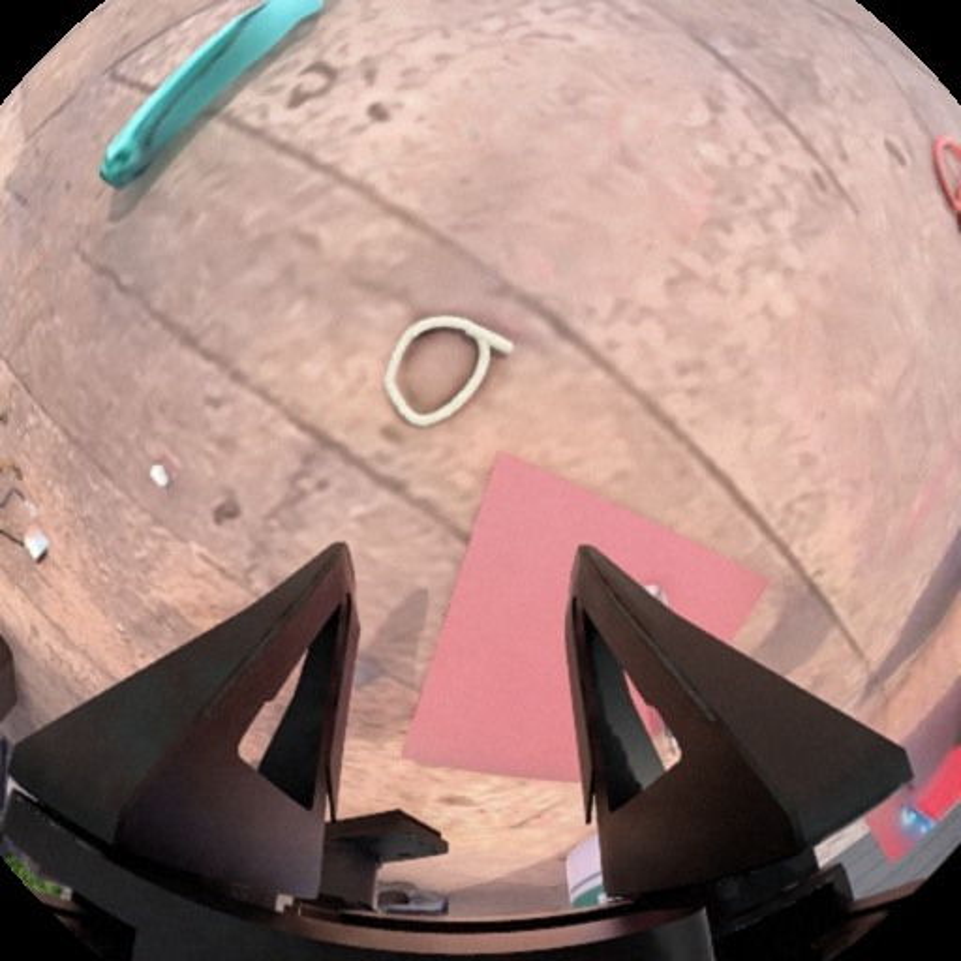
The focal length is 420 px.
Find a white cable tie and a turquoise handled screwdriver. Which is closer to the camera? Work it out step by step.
White cable tie: pixel (488, 340), depth ≈ 16.4 cm
Turquoise handled screwdriver: pixel (141, 147), depth ≈ 10.7 cm
Depths: 10.7 < 16.4
Closer to the camera: turquoise handled screwdriver
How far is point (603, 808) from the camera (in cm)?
6.5
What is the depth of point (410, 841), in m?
0.265
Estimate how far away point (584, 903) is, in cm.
25.4
